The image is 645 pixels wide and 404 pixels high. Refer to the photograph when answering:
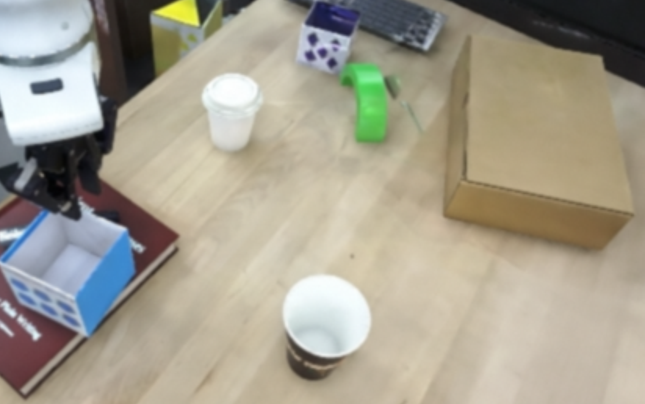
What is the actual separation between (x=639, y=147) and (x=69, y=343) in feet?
2.911

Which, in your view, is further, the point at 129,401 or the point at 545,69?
the point at 545,69

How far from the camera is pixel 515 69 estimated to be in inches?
36.06

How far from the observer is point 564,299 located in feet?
2.544

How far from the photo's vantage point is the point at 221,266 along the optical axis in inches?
28.52

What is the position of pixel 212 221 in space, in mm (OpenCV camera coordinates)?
(-148, 26, 763)

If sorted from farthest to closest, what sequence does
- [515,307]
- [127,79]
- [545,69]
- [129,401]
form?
[127,79] → [545,69] → [515,307] → [129,401]

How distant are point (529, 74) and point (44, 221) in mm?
721

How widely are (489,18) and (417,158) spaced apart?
42.1cm

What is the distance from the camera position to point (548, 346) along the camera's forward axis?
73.1cm

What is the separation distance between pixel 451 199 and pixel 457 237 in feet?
0.177

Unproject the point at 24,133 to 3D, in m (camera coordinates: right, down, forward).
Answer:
(-0.203, -0.046, 0.374)

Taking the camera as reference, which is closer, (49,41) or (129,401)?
(49,41)

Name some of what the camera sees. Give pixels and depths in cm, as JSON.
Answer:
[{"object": "brown cardboard box", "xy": [531, 130], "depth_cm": 83.3}, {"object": "paper cup", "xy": [320, 317], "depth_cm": 67.1}]

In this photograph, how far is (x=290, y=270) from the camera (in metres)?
0.738

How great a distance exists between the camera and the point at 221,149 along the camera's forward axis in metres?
0.842

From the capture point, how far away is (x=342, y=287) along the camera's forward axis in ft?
2.040

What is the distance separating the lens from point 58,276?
637mm
